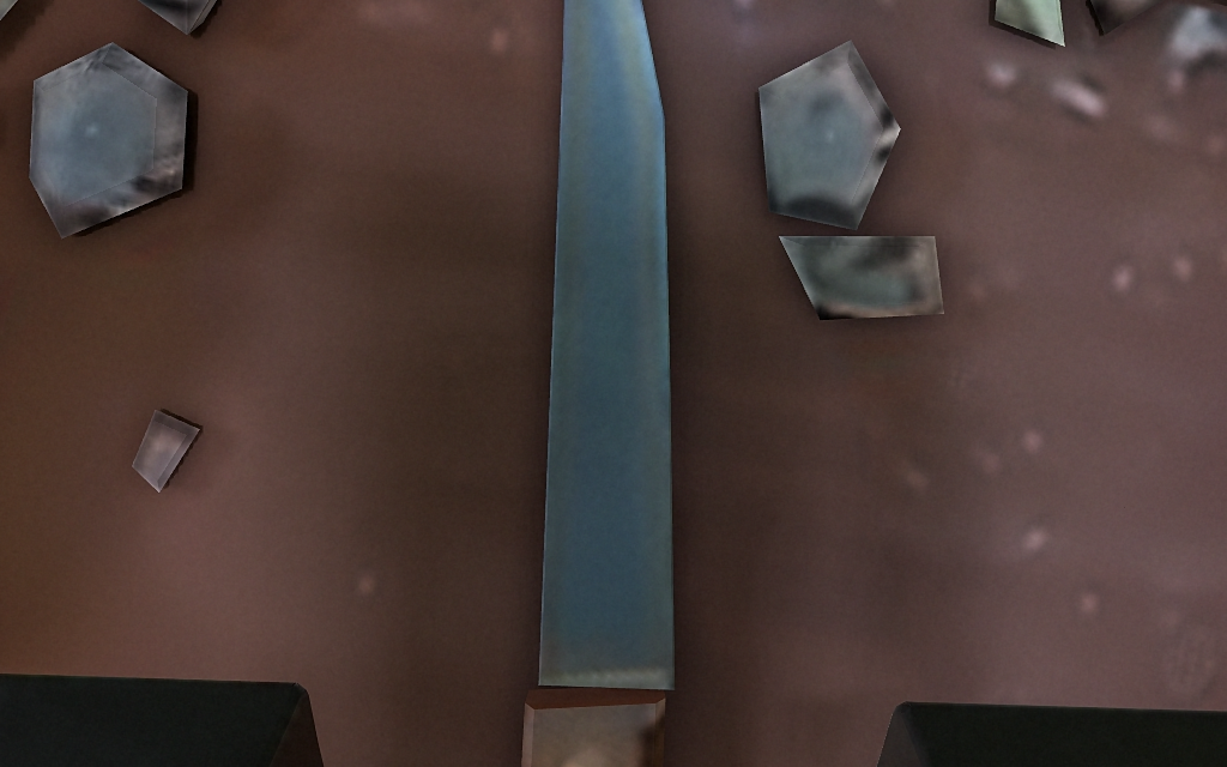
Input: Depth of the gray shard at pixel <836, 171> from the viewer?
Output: About 174 millimetres.
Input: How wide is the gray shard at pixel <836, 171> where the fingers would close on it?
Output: About 22 millimetres.
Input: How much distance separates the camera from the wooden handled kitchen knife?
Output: About 157 millimetres.
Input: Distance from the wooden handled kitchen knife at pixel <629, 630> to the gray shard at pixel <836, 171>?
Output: About 77 millimetres.
